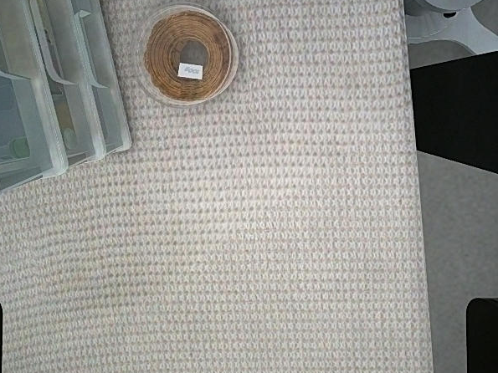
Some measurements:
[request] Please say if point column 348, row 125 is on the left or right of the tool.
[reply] Right.
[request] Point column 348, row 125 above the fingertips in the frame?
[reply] Yes.
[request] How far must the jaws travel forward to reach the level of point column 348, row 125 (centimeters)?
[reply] 27.4 centimeters.
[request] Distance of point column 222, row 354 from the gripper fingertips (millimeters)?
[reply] 378 millimeters.
